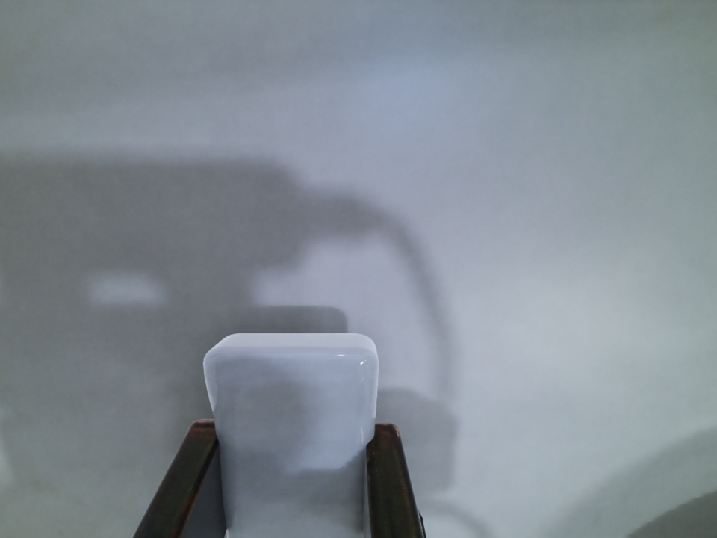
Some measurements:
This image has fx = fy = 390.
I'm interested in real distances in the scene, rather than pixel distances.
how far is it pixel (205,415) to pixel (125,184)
70 mm.

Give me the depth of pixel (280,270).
104 mm.

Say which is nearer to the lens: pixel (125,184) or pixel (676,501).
Pixel (125,184).

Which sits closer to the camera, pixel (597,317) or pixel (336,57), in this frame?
Pixel (336,57).

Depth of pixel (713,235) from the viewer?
110 mm.

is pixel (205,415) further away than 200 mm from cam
No.

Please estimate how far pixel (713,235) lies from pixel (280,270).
116 mm.

